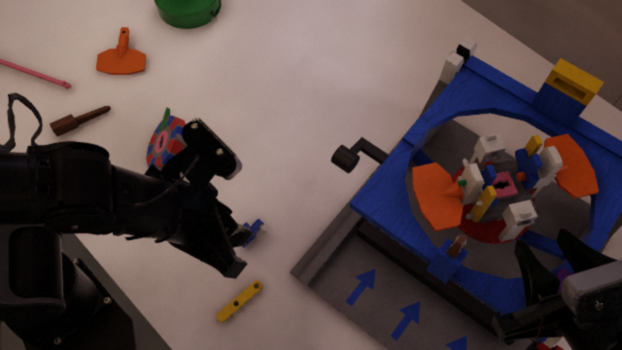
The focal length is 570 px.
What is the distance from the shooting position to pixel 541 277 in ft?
1.692

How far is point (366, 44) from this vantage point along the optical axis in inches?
37.07

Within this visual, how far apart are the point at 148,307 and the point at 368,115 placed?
16.58 inches

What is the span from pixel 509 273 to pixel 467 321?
3.50 inches

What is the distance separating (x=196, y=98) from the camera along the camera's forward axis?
2.915ft

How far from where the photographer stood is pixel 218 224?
1.874 feet

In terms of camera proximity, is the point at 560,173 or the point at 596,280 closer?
the point at 596,280

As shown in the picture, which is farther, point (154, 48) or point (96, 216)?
point (154, 48)

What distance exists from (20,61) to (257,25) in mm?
382

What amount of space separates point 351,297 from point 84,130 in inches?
18.43

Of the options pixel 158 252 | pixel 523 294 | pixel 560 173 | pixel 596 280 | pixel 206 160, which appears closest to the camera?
pixel 596 280

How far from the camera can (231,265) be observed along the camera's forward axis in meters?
0.553

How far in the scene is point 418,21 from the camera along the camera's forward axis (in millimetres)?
965

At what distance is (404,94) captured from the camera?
2.940ft

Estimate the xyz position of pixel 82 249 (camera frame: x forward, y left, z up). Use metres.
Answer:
(1.562, 0.623, -0.203)

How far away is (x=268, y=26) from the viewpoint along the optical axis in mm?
956

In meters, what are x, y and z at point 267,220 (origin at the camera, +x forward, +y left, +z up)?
(0.797, 0.060, -0.063)
